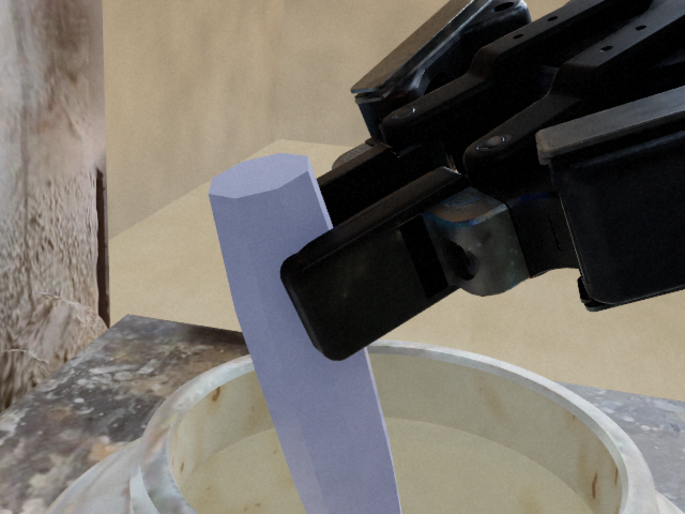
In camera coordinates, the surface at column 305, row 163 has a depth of 0.17 m.
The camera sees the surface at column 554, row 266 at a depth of 0.16 m.
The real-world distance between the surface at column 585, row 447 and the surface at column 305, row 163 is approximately 0.11 m.
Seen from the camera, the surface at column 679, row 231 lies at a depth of 0.15 m.
